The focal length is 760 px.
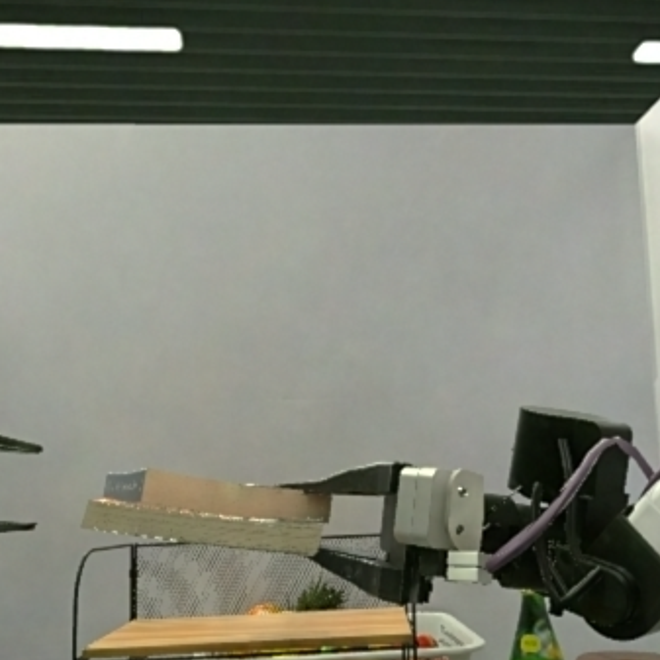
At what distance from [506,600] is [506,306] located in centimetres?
45.3

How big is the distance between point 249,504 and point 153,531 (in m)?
0.100

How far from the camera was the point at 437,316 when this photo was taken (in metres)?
1.188

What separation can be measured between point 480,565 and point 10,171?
41.54 inches

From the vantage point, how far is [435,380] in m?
1.168

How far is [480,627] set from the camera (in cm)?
110.2

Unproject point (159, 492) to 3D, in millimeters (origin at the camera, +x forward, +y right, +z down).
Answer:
(475, -107, 103)

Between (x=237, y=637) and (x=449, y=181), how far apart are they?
814 mm

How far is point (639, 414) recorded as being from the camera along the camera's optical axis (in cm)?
117.4

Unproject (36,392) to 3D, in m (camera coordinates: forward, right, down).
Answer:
(1.132, -0.431, 0.095)

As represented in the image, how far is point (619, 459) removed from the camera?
46.7 cm

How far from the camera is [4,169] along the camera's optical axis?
3.938 feet

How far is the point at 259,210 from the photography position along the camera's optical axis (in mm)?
1207

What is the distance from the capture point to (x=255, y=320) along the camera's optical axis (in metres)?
1.172

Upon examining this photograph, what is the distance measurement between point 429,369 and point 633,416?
330 millimetres

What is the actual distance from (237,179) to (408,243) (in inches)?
11.12

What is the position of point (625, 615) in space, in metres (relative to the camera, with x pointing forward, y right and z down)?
(0.400, 0.163, 0.158)

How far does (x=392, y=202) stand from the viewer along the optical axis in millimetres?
1221
